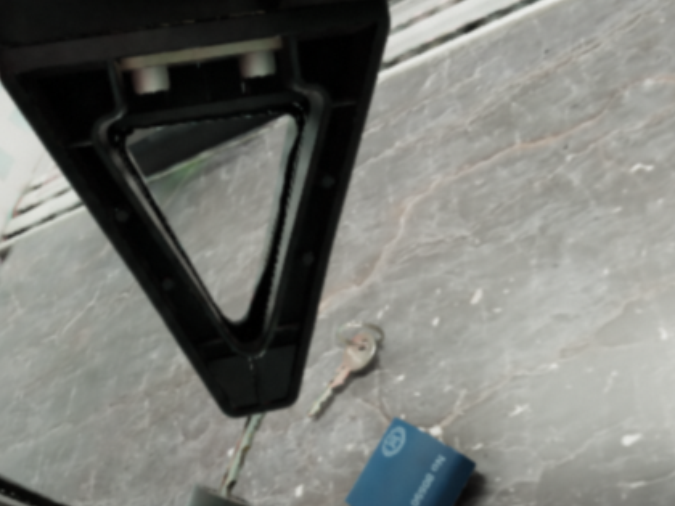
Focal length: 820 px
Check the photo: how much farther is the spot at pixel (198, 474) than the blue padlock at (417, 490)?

10.8 centimetres.

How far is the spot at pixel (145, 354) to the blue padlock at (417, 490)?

24.5 centimetres.

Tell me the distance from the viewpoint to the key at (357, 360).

33.3 centimetres.

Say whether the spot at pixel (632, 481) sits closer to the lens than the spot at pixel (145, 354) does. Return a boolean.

True

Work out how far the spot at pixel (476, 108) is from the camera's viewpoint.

38.1 centimetres.

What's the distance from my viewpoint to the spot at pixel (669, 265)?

26.3 centimetres.

